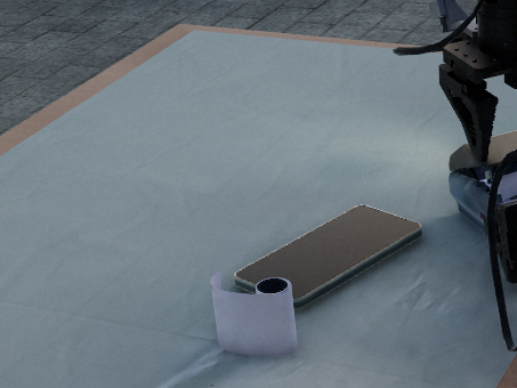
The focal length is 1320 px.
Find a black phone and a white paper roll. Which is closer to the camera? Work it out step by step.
Black phone: pixel (318, 255), depth: about 114.7 cm
White paper roll: pixel (261, 326), depth: about 101.9 cm
Depths: 101.9 < 114.7
Answer: white paper roll
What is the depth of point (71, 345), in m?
1.069
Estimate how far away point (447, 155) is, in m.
1.336
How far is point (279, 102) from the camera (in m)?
1.502
